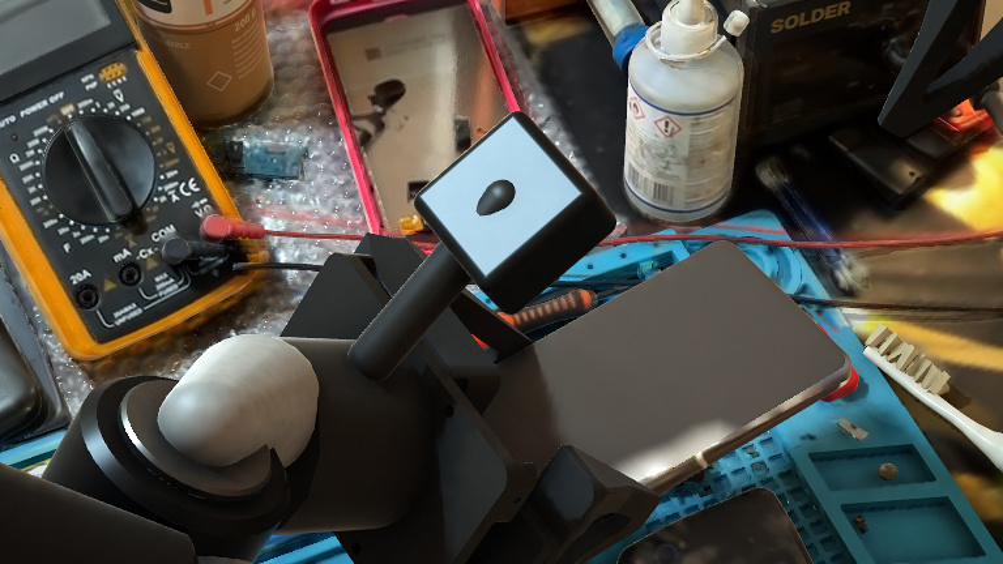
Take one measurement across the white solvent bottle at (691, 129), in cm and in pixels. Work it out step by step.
True size ≈ 4.6 cm
Opposite edges: (627, 127), (737, 132)
Size in the image = √((737 − 627)² + (132 − 127)²) = 110 px
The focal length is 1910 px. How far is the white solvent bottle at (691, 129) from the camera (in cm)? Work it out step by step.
Distance = focal length × true size ÷ size in the image = 1910 × 4.6 ÷ 110 = 79.9 cm
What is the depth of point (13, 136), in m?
0.758
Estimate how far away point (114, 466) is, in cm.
45.8
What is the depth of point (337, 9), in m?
0.887
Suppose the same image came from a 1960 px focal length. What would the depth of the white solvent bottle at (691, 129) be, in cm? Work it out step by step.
Distance = focal length × true size ÷ size in the image = 1960 × 4.6 ÷ 110 = 82.0 cm
